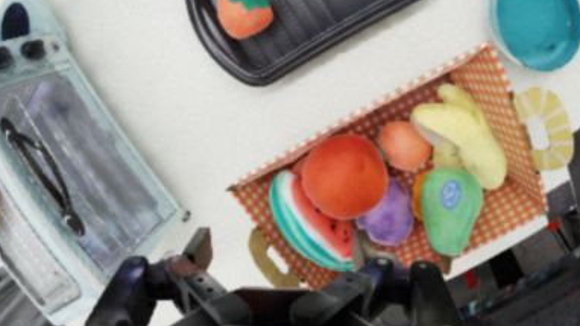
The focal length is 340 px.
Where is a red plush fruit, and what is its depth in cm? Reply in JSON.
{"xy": [334, 172], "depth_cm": 27.0}
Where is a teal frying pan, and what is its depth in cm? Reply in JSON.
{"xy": [523, 17], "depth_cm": 27.9}
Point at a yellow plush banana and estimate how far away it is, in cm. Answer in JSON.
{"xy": [450, 128], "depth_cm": 27.7}
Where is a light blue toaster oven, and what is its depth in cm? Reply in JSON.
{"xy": [25, 76], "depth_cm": 28.7}
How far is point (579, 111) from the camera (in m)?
0.30
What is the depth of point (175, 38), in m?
0.36
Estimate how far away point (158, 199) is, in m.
0.40
